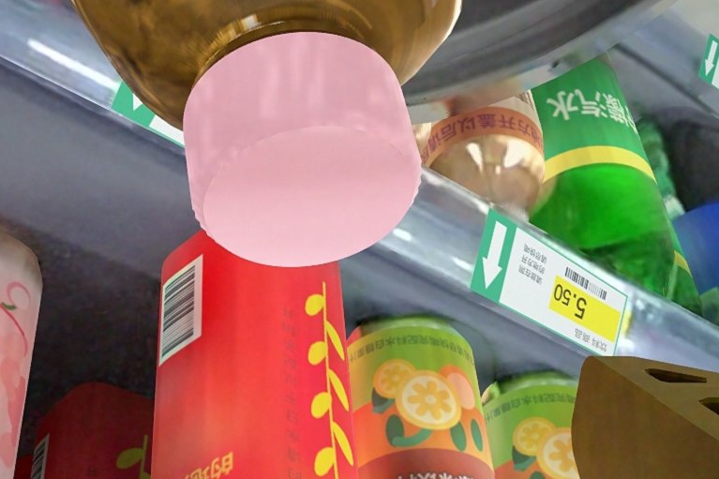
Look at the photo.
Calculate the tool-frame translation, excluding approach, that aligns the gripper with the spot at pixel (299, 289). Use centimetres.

Right: 2.1 cm / down: 14.6 cm.

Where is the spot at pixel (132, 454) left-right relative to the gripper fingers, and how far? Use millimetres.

Left: 56 mm.

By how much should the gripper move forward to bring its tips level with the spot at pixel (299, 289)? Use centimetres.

26.4 cm.

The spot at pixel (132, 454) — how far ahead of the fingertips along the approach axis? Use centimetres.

30.3 cm.

